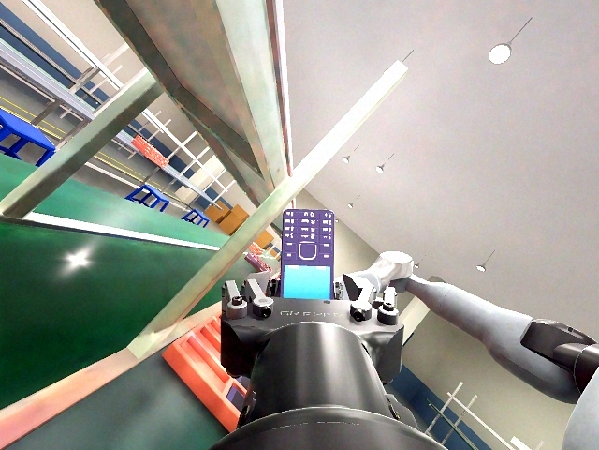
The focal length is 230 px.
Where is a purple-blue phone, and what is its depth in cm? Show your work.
Pixel: (301, 272)
Edge pixels: (280, 252), (334, 255)
Size in the image = sqrt((334 - 280)^2 + (255 - 252)^2) = 54 px
Physical size: about 5.5 cm
Depth = focal length * physical size / size in the image = 230 * 5.5 / 54 = 23.4 cm
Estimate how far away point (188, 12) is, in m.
0.257
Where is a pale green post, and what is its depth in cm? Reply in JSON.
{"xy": [156, 334], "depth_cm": 43.8}
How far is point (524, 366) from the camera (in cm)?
41.4
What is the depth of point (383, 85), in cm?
53.7
